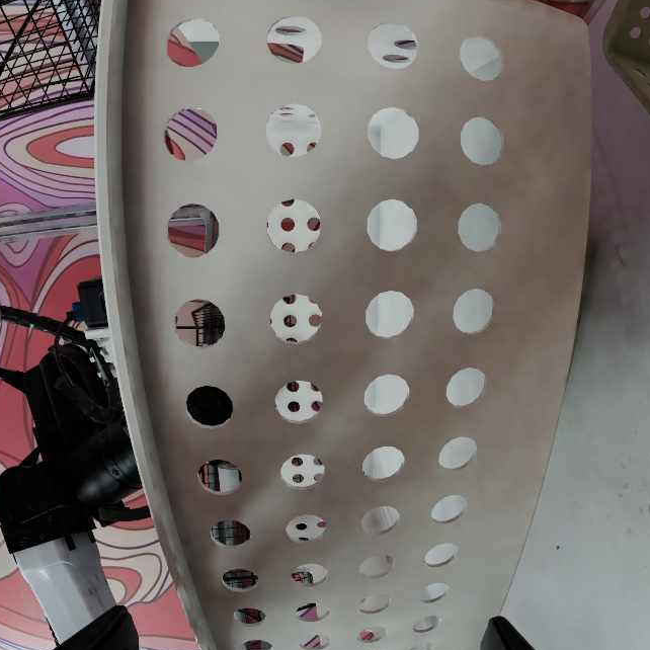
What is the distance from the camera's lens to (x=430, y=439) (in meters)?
0.08

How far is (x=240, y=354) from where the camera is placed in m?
0.07

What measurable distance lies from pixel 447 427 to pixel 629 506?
0.32m

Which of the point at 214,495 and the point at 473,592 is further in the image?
the point at 473,592

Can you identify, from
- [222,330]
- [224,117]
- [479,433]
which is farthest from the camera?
[222,330]

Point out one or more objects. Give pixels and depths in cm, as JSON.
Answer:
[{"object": "white basket", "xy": [405, 201], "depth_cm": 6.8}]

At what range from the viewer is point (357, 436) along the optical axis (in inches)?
3.12

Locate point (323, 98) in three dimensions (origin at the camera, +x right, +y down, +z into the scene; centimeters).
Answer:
(-0.1, -3.4, 6.2)

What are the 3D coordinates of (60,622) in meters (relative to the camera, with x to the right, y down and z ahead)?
(-0.207, 0.225, 0.249)

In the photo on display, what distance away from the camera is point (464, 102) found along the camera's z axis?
0.210 feet

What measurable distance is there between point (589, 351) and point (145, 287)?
0.39m

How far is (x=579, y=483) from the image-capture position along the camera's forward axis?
0.35 metres

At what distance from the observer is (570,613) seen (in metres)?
0.34

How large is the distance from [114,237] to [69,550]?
319 millimetres

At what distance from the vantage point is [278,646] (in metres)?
0.10

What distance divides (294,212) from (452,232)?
19.5cm

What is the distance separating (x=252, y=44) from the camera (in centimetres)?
5.8

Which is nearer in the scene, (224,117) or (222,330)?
(224,117)
